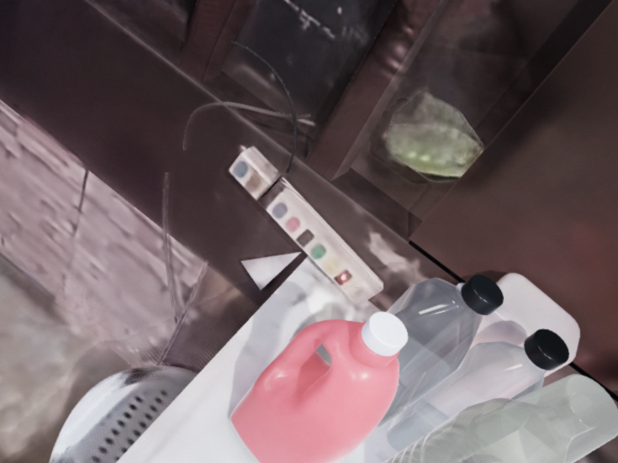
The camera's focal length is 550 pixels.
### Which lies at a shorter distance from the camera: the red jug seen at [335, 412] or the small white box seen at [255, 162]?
red jug

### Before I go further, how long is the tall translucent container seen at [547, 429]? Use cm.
9.2

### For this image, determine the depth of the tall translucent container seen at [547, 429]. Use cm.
45.6

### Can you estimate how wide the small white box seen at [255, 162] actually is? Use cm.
6.5

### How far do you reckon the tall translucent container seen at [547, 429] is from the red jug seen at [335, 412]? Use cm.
17.8

